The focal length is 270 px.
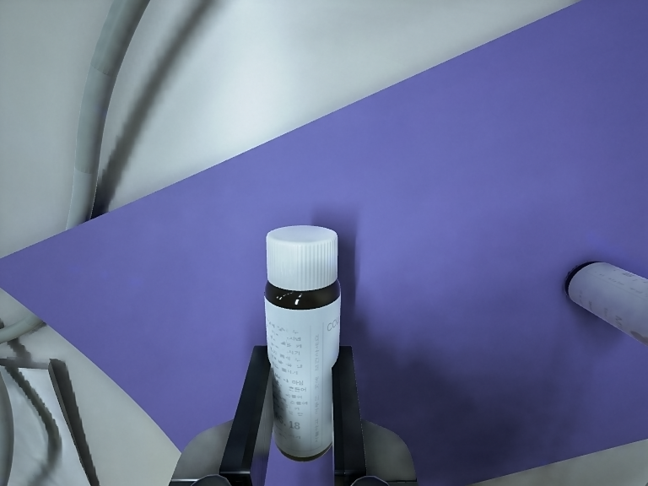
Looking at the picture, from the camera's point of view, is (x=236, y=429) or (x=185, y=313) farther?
(x=185, y=313)

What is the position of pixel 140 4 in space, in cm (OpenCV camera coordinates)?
(-5.8, -7.5, 8.6)

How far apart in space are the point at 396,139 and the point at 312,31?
53mm

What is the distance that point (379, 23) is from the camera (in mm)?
106

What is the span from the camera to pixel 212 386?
0.530 ft

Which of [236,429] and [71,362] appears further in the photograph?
[71,362]

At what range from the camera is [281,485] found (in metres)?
0.19

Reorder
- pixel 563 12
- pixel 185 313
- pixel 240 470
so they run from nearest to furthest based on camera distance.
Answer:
1. pixel 240 470
2. pixel 563 12
3. pixel 185 313

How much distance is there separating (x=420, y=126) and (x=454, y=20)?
4.0cm

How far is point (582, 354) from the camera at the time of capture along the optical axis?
157 mm

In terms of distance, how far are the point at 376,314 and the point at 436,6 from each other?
13.6 centimetres

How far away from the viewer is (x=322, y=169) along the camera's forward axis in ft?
0.40

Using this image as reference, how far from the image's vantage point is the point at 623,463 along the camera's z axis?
191 mm

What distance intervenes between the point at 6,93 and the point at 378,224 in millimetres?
167

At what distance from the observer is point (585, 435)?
178mm

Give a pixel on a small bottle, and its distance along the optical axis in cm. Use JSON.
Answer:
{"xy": [301, 255], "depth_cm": 7.2}

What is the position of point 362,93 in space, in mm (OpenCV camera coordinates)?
(16, -62, 114)

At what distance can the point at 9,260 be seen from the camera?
12.0 centimetres
